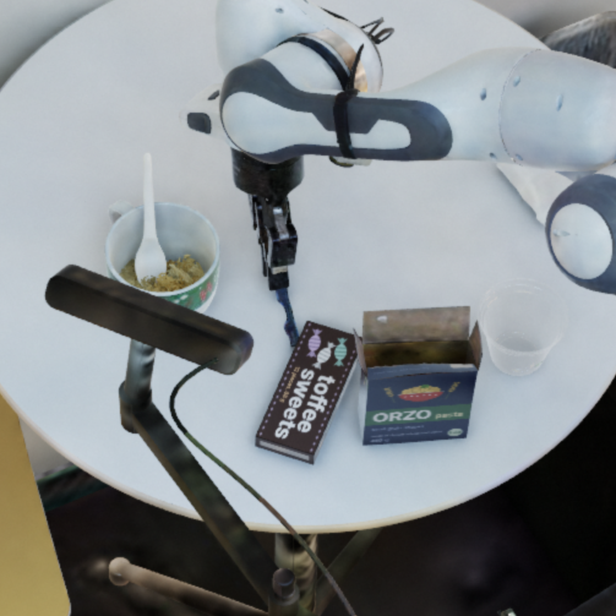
| range to the white spoon at pixel column 150, row 250 (cm) | 292 |
| depth at the open dark blue box at pixel column 441, row 368 (cm) | 273 |
| the candy package at pixel column 314, row 412 depth (cm) | 283 |
| distance camera to the spot at column 119, row 285 (cm) | 231 |
